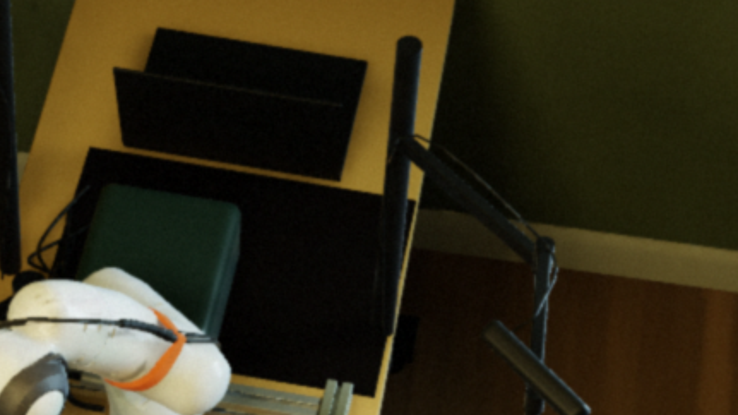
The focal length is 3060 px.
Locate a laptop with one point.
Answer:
(271, 129)

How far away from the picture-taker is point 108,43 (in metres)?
4.854

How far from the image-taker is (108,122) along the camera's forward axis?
4.741 metres

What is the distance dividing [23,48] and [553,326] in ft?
3.547

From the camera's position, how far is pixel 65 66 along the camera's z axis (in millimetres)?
4816

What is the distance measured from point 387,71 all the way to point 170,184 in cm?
42.2

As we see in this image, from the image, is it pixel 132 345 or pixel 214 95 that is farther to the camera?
pixel 214 95

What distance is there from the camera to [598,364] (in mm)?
5520

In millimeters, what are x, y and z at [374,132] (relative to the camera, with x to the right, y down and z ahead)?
(8, -116, 4759)

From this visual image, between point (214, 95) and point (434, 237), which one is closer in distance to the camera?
point (214, 95)

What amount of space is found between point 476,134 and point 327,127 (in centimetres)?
95.8

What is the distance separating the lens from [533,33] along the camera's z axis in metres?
5.249

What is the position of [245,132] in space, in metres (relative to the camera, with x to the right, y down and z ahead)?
(-0.185, -0.112, 4.590)

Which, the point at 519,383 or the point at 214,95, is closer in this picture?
the point at 214,95

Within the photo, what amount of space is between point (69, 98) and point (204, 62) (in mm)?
220

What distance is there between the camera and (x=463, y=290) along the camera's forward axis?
561.7 centimetres

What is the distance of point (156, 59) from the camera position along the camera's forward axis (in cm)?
481.1

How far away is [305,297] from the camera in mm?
4528
